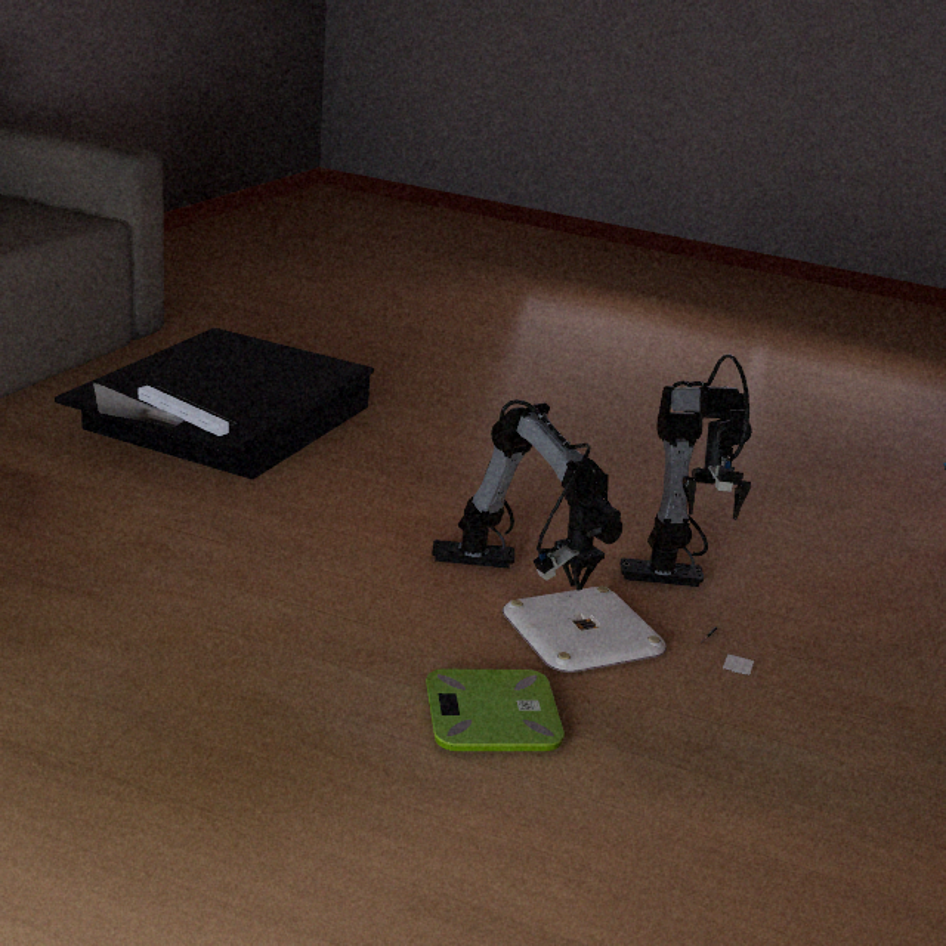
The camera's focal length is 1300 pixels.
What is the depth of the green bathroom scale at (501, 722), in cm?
259.0
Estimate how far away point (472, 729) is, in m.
2.507
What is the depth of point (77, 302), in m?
3.969
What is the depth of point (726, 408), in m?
2.796
